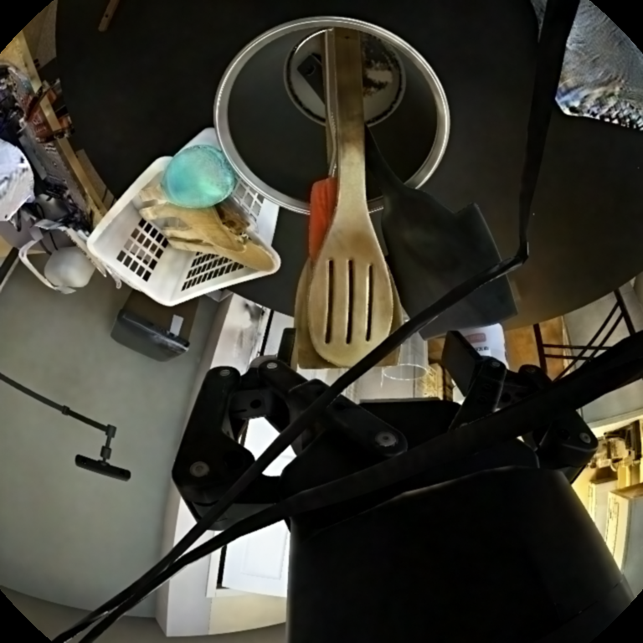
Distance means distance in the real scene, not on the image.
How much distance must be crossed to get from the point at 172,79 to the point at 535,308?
0.75 m

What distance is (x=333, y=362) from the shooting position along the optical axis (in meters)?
0.20

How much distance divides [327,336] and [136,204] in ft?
1.43

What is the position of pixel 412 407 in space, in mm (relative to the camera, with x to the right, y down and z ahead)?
(32, 30, 94)

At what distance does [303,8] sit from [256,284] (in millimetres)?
499

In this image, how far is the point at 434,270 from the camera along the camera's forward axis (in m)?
0.19

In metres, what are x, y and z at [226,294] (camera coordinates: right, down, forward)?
(-0.668, -0.191, 1.947)

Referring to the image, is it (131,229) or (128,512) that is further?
(128,512)

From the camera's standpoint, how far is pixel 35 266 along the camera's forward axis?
3.549 ft

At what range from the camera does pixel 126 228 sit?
1.307 ft

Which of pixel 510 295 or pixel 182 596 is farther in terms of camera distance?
pixel 182 596

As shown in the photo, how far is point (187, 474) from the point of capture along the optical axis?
0.204ft

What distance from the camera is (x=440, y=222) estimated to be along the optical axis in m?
0.17

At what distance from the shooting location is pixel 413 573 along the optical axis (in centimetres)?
2.8

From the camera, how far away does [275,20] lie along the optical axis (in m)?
0.17

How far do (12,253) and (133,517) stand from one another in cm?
150.7

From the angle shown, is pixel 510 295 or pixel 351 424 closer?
pixel 351 424
